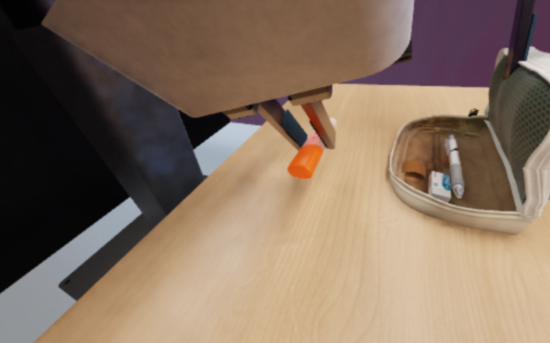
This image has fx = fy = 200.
What's the depth of the clear grey pen at (455, 182) in this frame? Roughly is fine. Write numbers in words.
=> Twenty-three centimetres.
Is the spot at pixel (12, 184) farther from the camera than the spot at pixel (545, 57)? Reply YES or NO.
=> YES.
Find the distance between the spot at pixel (136, 316) and the camera. Roughly is fine. Write numbers in words.
=> Sixteen centimetres.
Any idea how far the spot at pixel (514, 285) is from the clear grey pen at (455, 182)? Roughly is fine. Write numbers in words.
=> Eleven centimetres.
Can you tell me which is farther away, the spot at pixel (243, 286) or the spot at pixel (37, 193)?
=> The spot at pixel (37, 193).
